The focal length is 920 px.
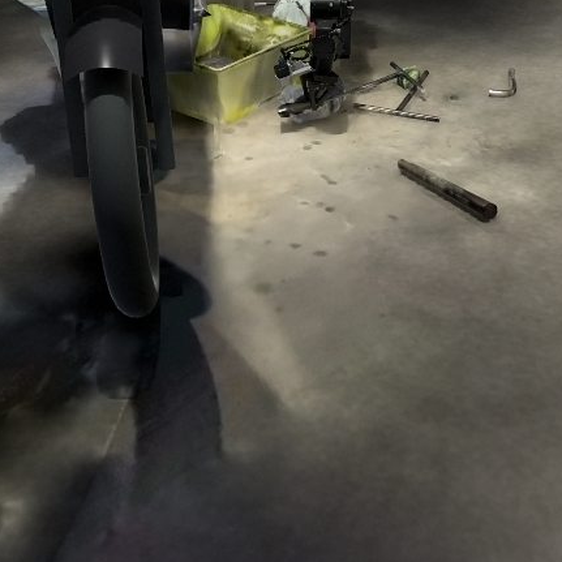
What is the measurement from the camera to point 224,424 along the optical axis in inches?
56.12

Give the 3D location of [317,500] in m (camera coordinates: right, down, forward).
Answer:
(0.051, 0.306, 1.298)

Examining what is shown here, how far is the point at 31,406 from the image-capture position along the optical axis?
1.47 meters

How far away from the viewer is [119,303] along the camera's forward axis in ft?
4.86

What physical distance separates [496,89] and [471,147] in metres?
0.35

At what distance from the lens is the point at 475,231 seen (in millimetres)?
1853

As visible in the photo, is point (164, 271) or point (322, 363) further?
point (164, 271)

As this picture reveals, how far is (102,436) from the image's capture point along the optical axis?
1413 millimetres

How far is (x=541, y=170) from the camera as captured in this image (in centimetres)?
204.6

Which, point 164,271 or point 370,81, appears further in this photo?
point 370,81

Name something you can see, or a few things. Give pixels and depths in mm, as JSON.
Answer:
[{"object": "dark bar", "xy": [460, 196], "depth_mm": 1908}]

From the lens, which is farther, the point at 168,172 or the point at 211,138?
the point at 211,138

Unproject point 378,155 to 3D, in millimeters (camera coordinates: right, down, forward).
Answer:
(228, -292, 2129)

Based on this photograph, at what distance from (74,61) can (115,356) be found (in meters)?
0.50

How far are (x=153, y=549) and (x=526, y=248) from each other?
955 mm

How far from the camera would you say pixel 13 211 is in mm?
1970

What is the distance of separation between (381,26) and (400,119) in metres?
0.67

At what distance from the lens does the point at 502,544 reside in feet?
4.03
